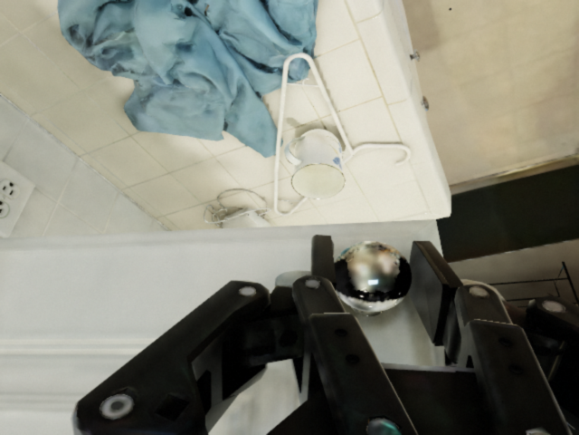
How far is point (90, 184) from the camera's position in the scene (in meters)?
0.86

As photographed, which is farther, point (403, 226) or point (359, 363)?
point (403, 226)

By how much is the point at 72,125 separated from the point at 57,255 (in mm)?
653

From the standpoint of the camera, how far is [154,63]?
0.59m

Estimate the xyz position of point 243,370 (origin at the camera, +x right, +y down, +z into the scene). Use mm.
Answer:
(-13, 43, 121)

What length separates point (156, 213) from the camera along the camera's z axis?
3.238 feet

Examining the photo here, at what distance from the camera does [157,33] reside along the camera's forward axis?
0.56 metres

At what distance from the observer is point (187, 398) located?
81mm

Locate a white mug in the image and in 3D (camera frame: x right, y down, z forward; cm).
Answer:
[314, 159], at (4.0, -9.4, 69.9)

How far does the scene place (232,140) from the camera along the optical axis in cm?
79.3

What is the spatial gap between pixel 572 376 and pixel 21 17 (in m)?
0.75

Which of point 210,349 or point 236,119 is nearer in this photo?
point 210,349

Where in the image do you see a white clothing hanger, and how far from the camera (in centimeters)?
(348, 151), 79.2 centimeters

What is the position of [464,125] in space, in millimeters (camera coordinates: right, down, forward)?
(776, -407, 1918)

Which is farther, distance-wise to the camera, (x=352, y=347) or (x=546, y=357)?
(x=546, y=357)

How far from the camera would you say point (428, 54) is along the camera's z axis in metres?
1.65

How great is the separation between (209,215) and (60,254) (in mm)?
771

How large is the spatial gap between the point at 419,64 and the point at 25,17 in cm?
141.7

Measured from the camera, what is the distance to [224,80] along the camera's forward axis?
0.64 m
